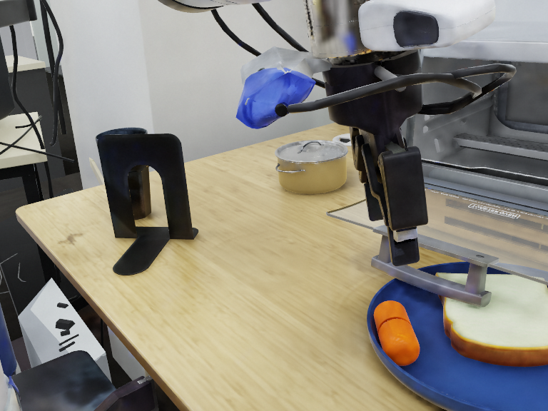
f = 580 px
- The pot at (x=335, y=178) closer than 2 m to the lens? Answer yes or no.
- yes
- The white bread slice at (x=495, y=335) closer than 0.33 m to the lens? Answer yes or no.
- no
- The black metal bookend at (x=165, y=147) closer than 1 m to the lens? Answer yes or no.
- yes
